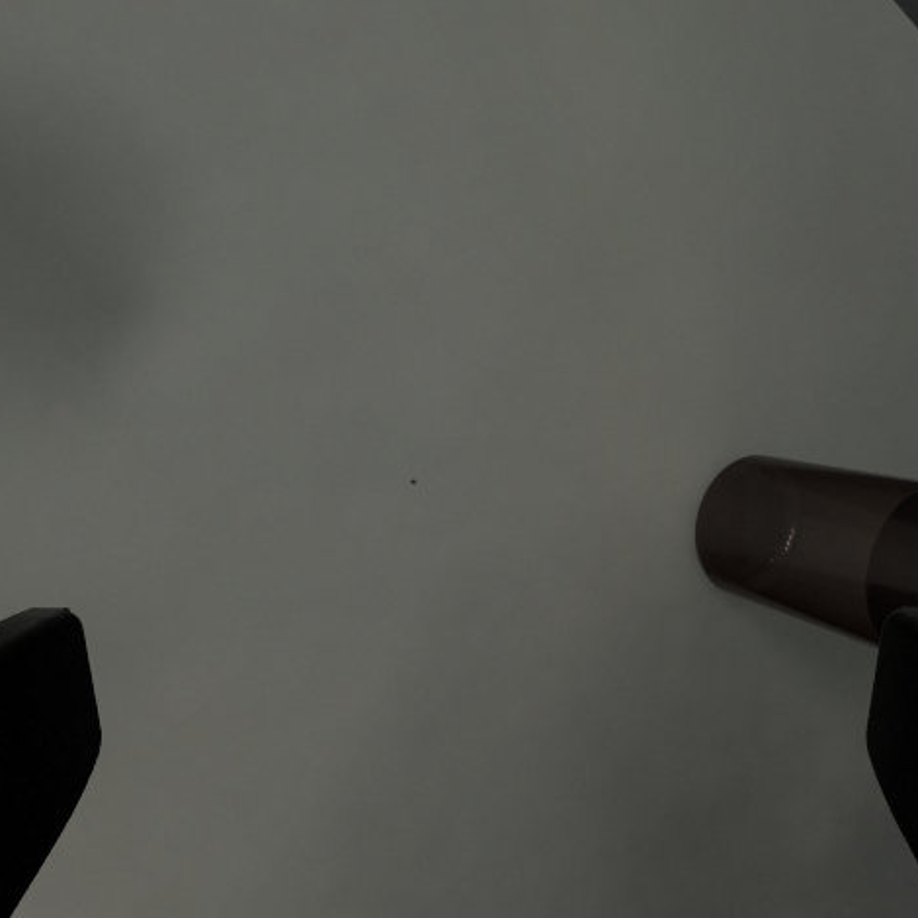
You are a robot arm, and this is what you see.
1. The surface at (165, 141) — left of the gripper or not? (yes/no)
Yes
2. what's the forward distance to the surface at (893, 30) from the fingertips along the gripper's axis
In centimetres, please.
35.9 cm
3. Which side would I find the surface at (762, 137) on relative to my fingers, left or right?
Right
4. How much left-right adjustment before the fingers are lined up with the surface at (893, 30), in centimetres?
Right by 18.2 cm
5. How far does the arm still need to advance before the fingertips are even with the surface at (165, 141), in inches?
7.1 in
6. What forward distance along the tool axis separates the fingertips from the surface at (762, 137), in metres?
0.308 m
